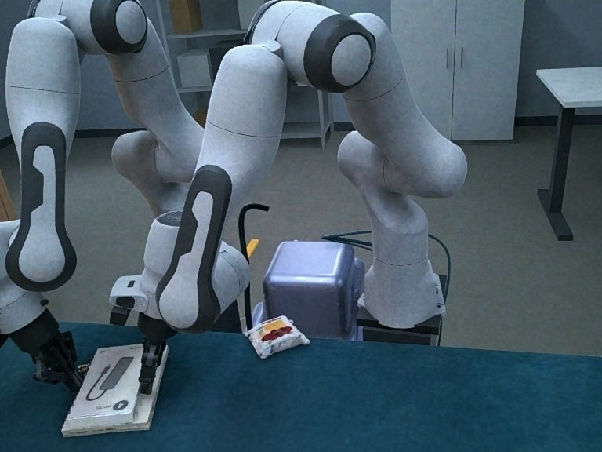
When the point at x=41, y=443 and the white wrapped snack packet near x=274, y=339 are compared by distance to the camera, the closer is the point at x=41, y=443.
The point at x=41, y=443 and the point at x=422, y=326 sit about 735mm from each other.
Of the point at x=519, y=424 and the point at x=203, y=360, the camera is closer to the point at x=519, y=424.
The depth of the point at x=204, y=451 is 897mm.
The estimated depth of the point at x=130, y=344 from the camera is 1170mm.
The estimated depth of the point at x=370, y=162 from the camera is 1011mm.
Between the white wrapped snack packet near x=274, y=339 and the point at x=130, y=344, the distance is 321mm.
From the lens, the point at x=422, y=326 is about 1112mm away.
